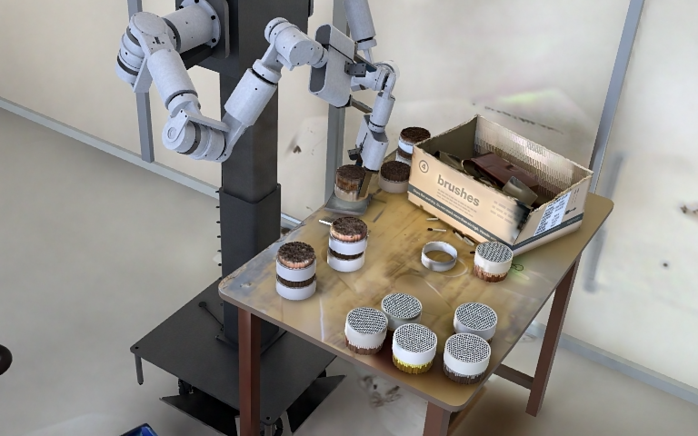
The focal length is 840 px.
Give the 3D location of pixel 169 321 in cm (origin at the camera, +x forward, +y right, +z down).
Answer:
(284.2, -61.1, 35.1)

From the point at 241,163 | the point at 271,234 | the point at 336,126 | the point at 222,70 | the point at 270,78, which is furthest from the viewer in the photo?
the point at 336,126

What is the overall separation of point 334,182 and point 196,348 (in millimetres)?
1105

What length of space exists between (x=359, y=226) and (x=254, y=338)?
0.409 meters

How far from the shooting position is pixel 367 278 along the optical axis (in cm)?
212.3

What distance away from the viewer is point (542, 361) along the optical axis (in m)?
2.834

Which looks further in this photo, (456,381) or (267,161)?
(267,161)

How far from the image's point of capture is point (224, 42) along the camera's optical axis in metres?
2.020

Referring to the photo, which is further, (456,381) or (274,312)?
(274,312)

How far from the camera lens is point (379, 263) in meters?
2.178

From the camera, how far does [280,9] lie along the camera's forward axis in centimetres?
215.2

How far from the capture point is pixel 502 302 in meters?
2.072

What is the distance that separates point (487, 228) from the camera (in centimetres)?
222.3

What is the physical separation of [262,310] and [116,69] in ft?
2.142

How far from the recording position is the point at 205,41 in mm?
2021

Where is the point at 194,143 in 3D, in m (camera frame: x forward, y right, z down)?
(1.653, -0.307, -0.148)

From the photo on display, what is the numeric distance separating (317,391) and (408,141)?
90.9cm
